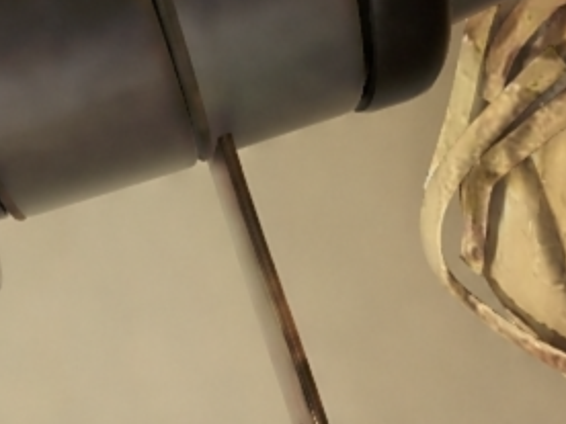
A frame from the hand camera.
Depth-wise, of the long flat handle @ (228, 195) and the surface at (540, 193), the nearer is the long flat handle @ (228, 195).
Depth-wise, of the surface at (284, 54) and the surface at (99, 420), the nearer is the surface at (284, 54).
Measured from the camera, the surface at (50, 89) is 19 cm away.
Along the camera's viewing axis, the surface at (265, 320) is 22 cm out.
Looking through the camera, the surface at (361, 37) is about 20 cm away.
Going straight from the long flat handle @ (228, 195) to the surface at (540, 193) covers 58 cm.
